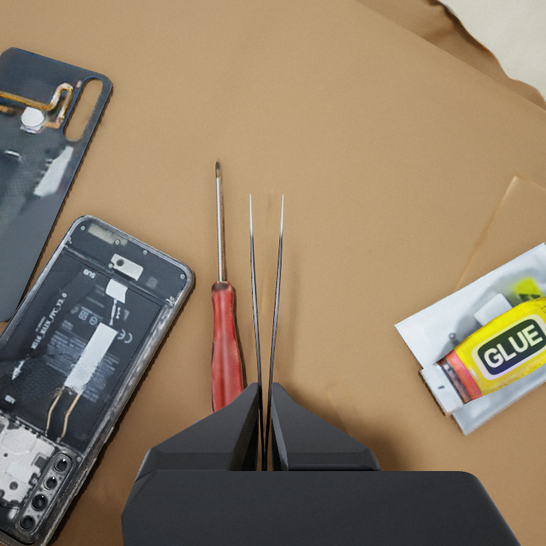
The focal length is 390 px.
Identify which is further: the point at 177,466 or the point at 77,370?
the point at 77,370

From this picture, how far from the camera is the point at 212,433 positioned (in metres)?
0.096

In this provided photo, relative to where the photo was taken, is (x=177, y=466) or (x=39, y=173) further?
(x=39, y=173)

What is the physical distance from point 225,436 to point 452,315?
0.539 feet

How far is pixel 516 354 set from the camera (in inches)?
8.06

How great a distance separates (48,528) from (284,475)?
0.178 m

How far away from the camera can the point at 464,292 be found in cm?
21.8

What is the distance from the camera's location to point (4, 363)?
203 millimetres

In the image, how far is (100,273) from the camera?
0.211 m

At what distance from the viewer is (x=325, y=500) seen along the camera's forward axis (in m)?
0.075

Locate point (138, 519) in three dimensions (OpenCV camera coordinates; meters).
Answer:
(-0.024, 0.044, 0.071)

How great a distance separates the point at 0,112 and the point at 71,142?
0.154 ft

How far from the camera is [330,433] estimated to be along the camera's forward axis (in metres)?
0.096

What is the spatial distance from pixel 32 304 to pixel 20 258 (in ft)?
0.096

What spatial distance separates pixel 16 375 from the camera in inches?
7.96

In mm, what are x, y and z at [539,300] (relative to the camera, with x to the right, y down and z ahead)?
(141, 15, 208)

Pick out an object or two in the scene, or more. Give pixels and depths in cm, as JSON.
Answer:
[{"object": "yellow glue tube", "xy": [453, 377], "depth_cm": 20.5}, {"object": "dark metal tweezers", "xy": [265, 455], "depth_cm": 15.2}, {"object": "red handled screwdriver", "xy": [227, 388], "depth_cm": 19.5}, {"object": "black opened smartphone", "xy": [40, 439], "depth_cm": 19.8}]
